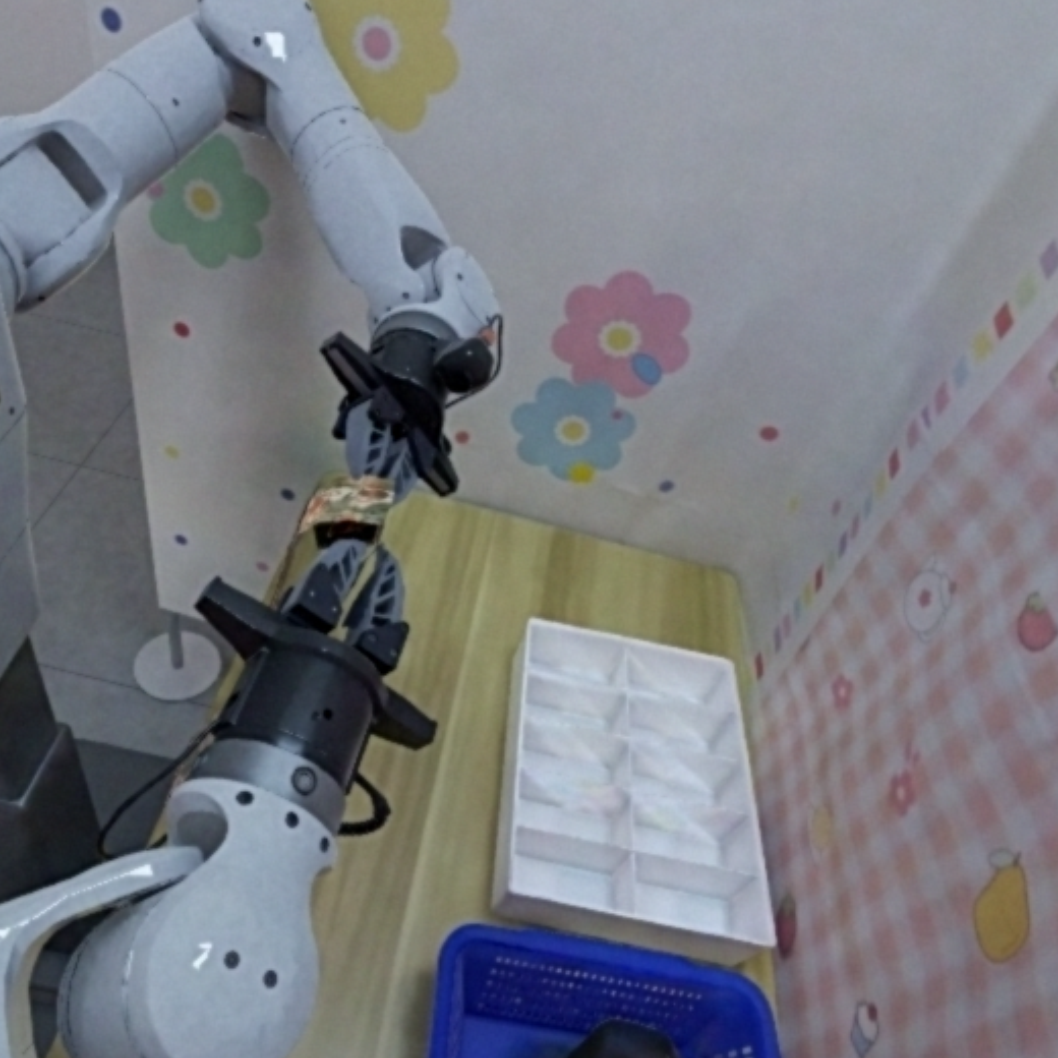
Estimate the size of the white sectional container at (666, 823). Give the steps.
Real size ≈ 32.9 cm
Edges: (632, 943), (658, 645)
Size in the image = √((658 − 632)² + (943 − 645)²) = 299 px
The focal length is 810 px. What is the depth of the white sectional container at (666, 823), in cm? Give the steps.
Depth = focal length × real size / size in the image = 810 × 32.9 / 299 = 89.1 cm
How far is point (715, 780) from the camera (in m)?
0.879
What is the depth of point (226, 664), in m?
1.784
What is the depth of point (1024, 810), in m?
0.538
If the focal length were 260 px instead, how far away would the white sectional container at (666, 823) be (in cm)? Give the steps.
Depth = focal length × real size / size in the image = 260 × 32.9 / 299 = 28.6 cm
